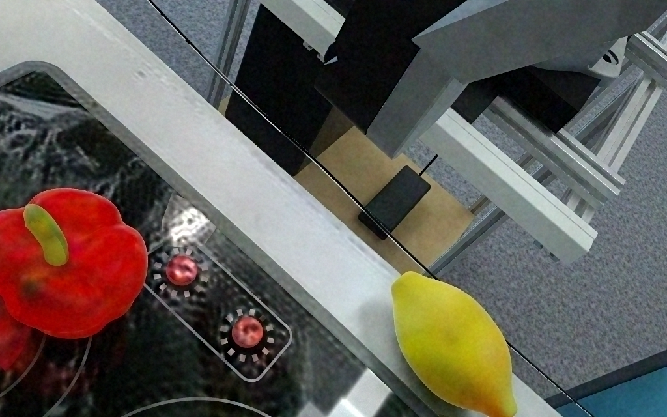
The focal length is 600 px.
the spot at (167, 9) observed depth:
1210 mm.
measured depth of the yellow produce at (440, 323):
236 mm.
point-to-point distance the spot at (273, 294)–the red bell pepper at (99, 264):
87 mm.
